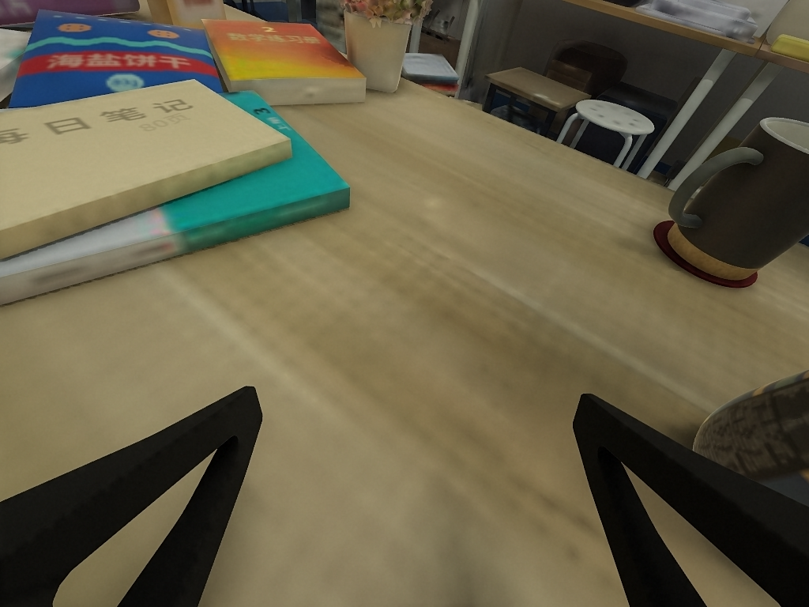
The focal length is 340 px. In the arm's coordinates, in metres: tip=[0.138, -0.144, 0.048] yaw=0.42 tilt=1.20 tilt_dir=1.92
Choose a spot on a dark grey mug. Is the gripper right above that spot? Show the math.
Dark grey mug: pixel (722, 232)
Spot straight below the gripper: (389, 469)
Error right in the image ≈ 0.252 m
Error up in the image ≈ 0.184 m
Image right, in the arm's axes = (cos(yaw), sin(yaw)) = (cos(0.42), sin(0.42)) = (0.913, 0.408)
Image up, in the arm's axes = (-sin(yaw), cos(yaw)) = (-0.408, 0.913)
Move = error right × image right + error up × image up = 0.252 × (0.913, 0.408) + 0.184 × (-0.408, 0.913) = (0.155, 0.271) m
Target = tip + move = (0.138, -0.144) + (0.155, 0.271) = (0.293, 0.127) m
Distance to move = √(0.155² + 0.271²) = 0.312 m
Lined up (within 0.02 m)? 0.312 ≥ 0.02, so no
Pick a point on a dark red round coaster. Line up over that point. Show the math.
Dark red round coaster: pixel (662, 236)
Spot straight below the gripper: (389, 469)
Error right in the image ≈ 0.246 m
Error up in the image ≈ 0.223 m
Image right, in the arm's axes = (cos(yaw), sin(yaw)) = (cos(0.42), sin(0.42)) = (0.913, 0.408)
Image up, in the arm's axes = (-sin(yaw), cos(yaw)) = (-0.408, 0.913)
Move = error right × image right + error up × image up = 0.246 × (0.913, 0.408) + 0.223 × (-0.408, 0.913) = (0.134, 0.304) m
Target = tip + move = (0.138, -0.144) + (0.134, 0.304) = (0.272, 0.160) m
Distance to move = √(0.134² + 0.304²) = 0.332 m
Lined up already (within 0.02 m)? 0.332 ≥ 0.02, so no
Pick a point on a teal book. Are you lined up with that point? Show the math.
Teal book: pixel (33, 275)
Spot straight below the gripper: (389, 469)
Error right in the image ≈ -0.202 m
Error up in the image ≈ 0.080 m
Image right, in the arm's axes = (cos(yaw), sin(yaw)) = (cos(0.42), sin(0.42)) = (0.913, 0.408)
Image up, in the arm's axes = (-sin(yaw), cos(yaw)) = (-0.408, 0.913)
Move = error right × image right + error up × image up = -0.202 × (0.913, 0.408) + 0.080 × (-0.408, 0.913) = (-0.217, -0.009) m
Target = tip + move = (0.138, -0.144) + (-0.217, -0.009) = (-0.079, -0.153) m
Distance to move = √((-0.217)² + (-0.009)²) = 0.217 m
Lined up (within 0.02 m)? 0.217 ≥ 0.02, so no
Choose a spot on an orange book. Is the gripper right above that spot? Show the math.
Orange book: pixel (321, 77)
Spot straight below the gripper: (389, 469)
Error right in the image ≈ -0.108 m
Error up in the image ≈ 0.406 m
Image right, in the arm's axes = (cos(yaw), sin(yaw)) = (cos(0.42), sin(0.42)) = (0.913, 0.408)
Image up, in the arm's axes = (-sin(yaw), cos(yaw)) = (-0.408, 0.913)
Move = error right × image right + error up × image up = -0.108 × (0.913, 0.408) + 0.406 × (-0.408, 0.913) = (-0.264, 0.327) m
Target = tip + move = (0.138, -0.144) + (-0.264, 0.327) = (-0.126, 0.183) m
Distance to move = √((-0.264)² + 0.327²) = 0.420 m
Lined up (within 0.02 m)? 0.420 ≥ 0.02, so no
